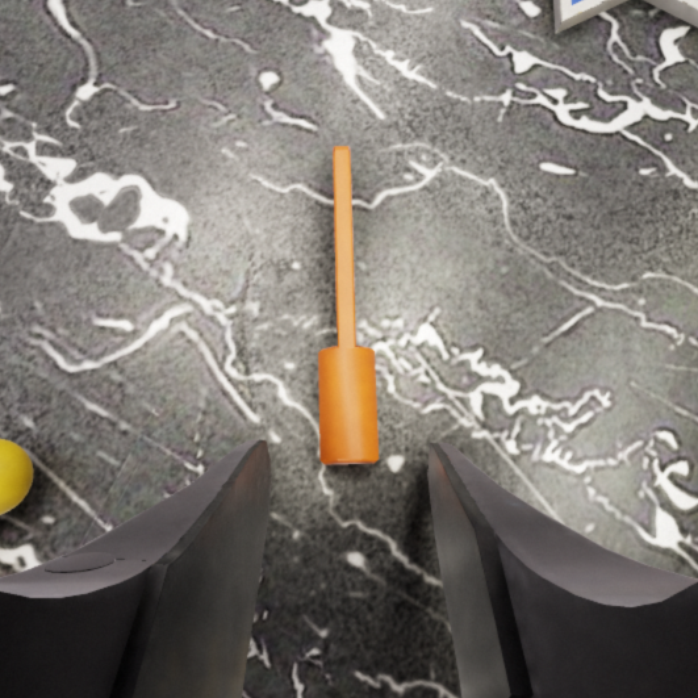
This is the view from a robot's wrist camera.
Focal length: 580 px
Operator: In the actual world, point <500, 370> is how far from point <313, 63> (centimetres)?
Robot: Approx. 11.4 centimetres
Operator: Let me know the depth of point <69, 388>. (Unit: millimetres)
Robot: Approx. 163 millimetres
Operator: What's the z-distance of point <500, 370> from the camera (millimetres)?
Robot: Approx. 166 millimetres
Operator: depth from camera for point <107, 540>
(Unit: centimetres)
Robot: Approx. 8.6 centimetres
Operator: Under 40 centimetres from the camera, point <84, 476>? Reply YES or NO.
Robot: YES
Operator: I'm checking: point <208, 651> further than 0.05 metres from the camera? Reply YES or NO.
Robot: YES
